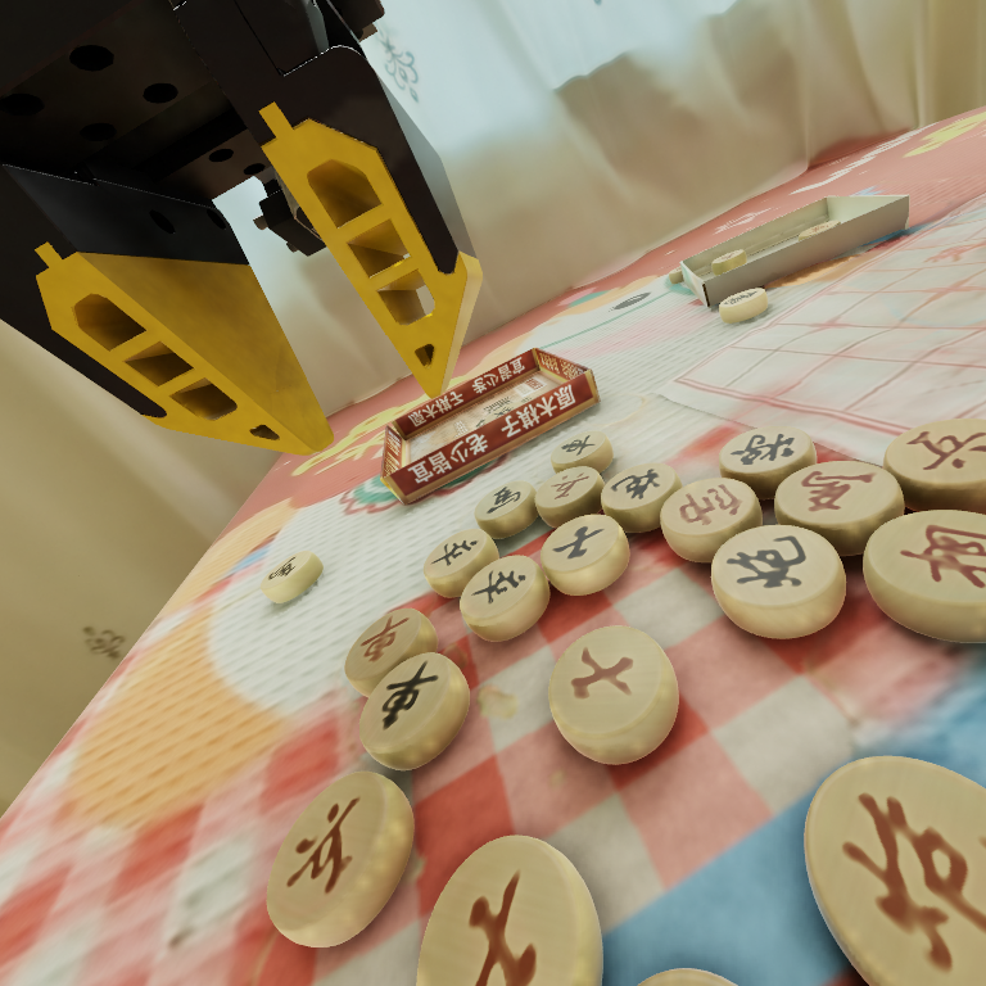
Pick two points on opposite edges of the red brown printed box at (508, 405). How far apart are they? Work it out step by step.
Physical size ≈ 13.0 cm
Edge pixels: (380, 473), (584, 366)
Apparent size = √((584 − 380)² + (473 − 366)²) = 230 px
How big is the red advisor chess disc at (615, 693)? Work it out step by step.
Physical size ≈ 2.5 cm
Edge pixels: (568, 741), (661, 648)
Apparent size = √((661 − 568)² + (741 − 648)²) = 132 px
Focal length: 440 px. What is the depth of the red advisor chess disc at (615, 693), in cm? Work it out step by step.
Depth = focal length × physical size / apparent size = 440 × 2.5 / 132 = 8.3 cm
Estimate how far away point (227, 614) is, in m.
0.218
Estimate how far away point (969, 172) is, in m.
0.314
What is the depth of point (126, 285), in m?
0.095
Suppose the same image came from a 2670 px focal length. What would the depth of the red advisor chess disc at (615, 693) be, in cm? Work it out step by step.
Depth = focal length × physical size / apparent size = 2670 × 2.5 / 132 = 50.6 cm
